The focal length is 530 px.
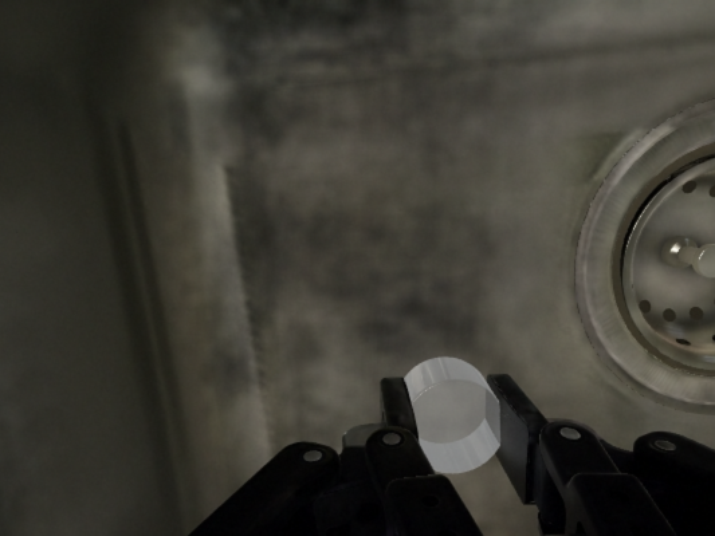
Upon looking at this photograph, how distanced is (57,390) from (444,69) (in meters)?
0.14

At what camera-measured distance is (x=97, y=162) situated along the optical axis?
13.1cm

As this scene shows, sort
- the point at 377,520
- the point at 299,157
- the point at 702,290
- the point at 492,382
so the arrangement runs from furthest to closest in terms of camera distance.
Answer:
the point at 702,290, the point at 299,157, the point at 492,382, the point at 377,520

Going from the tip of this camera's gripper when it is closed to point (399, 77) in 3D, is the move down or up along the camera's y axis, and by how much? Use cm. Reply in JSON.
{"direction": "up", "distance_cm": 10.5}

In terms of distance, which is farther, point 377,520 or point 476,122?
point 476,122

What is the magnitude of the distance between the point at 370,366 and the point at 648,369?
0.337 feet

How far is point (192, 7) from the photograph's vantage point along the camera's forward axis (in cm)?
15.4

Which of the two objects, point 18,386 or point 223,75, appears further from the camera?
point 223,75

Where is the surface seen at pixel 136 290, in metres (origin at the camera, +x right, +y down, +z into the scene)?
(-0.062, 0.006, 0.147)

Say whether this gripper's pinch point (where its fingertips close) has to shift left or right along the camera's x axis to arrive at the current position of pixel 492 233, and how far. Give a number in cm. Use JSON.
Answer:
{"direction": "right", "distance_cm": 2.0}

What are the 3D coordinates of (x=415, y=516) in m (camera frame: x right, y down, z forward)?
(0.010, 0.041, 0.087)

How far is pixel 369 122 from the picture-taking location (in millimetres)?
177

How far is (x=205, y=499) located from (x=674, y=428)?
17.3cm

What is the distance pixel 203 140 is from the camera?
170 millimetres

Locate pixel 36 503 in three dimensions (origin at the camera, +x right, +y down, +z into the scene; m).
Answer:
(-0.059, 0.043, 0.096)

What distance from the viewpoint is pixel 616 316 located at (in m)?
0.19

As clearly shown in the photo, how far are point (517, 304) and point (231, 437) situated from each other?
11.3 centimetres

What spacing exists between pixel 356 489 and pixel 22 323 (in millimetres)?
74

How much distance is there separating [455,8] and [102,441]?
0.517ft

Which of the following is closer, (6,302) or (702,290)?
(6,302)

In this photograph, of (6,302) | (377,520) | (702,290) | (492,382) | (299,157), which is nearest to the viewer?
(6,302)

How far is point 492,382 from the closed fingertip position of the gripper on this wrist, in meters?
0.02

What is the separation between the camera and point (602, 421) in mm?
199

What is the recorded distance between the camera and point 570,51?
0.17 m

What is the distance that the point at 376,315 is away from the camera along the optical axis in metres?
0.19

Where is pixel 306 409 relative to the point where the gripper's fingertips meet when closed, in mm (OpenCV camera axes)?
(-46, 10, 28)

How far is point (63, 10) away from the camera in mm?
114
